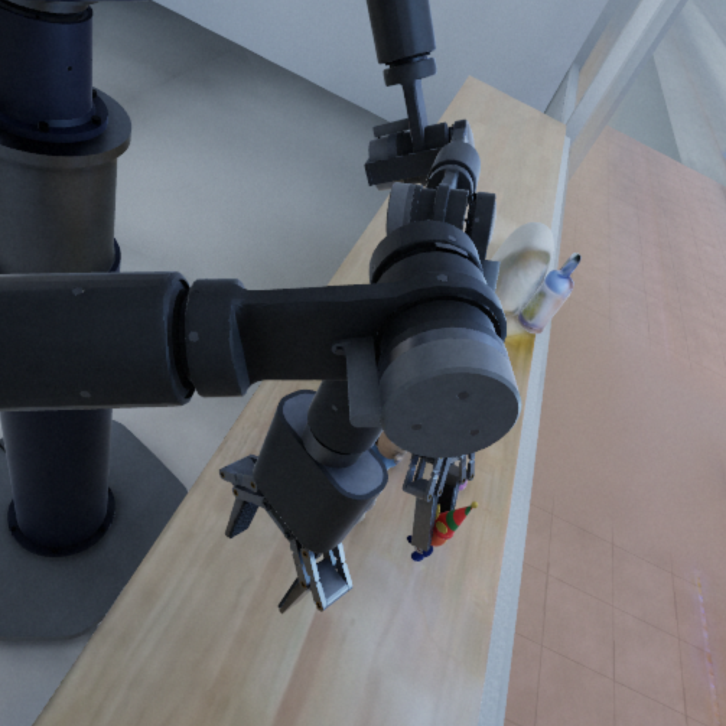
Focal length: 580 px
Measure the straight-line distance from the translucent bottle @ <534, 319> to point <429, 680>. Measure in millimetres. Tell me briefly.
706 mm

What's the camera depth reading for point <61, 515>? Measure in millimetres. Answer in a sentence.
It's roughly 1158 mm from the lens.

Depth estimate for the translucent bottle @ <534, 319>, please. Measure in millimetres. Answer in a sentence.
It's 1122 mm away.

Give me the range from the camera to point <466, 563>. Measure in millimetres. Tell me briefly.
Approximately 740 mm.

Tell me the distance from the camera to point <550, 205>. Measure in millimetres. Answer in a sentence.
The camera is 1589 mm from point <550, 205>.

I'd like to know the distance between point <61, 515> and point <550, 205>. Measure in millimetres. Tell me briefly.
Estimated: 1395 mm.

